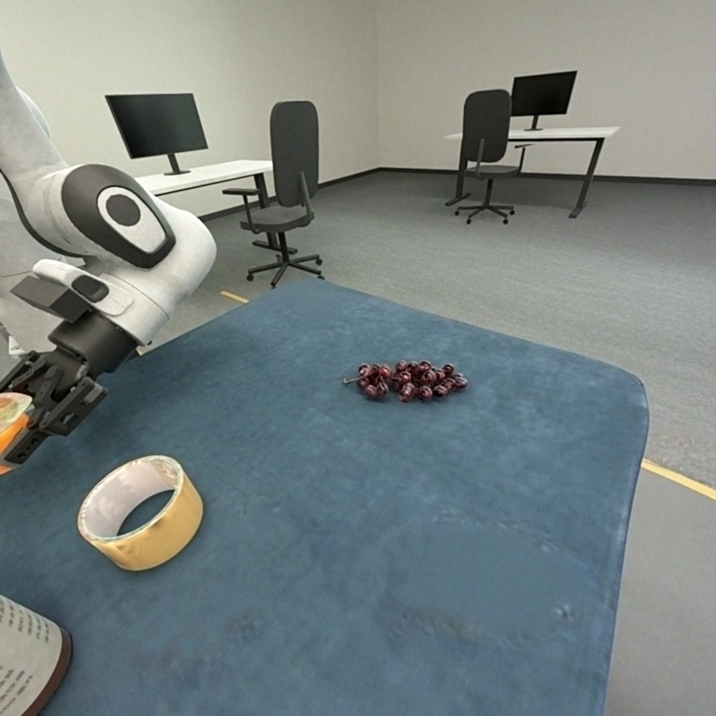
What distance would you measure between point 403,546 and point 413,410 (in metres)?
0.175

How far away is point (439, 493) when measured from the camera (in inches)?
13.67

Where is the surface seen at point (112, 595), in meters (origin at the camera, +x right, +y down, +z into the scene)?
(-0.216, 0.209, 0.291)

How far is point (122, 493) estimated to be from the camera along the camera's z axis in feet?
1.114

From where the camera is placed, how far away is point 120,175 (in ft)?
1.166

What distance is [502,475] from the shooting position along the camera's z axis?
36.0 cm

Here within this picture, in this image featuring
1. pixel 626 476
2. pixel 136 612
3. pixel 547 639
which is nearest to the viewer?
pixel 547 639

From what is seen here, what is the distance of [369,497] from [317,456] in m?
0.082

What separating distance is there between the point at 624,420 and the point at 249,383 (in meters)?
0.509

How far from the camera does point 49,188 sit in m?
0.342

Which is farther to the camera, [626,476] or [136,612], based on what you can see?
[626,476]

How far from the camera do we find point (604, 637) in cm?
24.8

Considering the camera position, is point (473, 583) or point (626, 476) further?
point (626, 476)

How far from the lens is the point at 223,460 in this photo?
39.8cm

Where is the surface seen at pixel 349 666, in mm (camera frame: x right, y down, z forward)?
(-6, 228, 244)

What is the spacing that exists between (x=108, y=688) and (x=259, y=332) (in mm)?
484

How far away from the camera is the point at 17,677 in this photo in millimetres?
216

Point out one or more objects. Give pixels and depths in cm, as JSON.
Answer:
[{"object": "yellow tape roll", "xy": [125, 484], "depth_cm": 33.9}]
